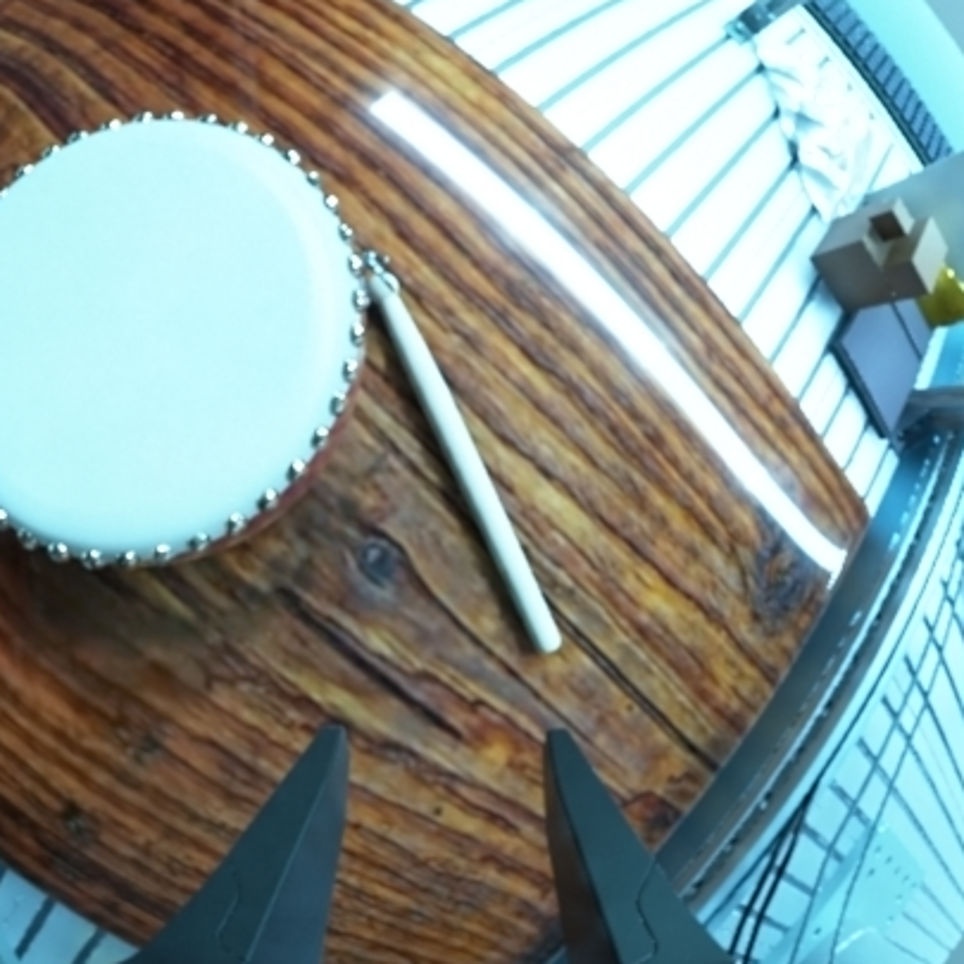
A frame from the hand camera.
point (584, 424) distance (gripper tips): 25.6 cm.
left or right from the jaws to the drum near (213, 274): Left.
depth to the wooden drumstick near (477, 496): 29.8 cm.
gripper tip distance to point (315, 382): 11.8 cm.
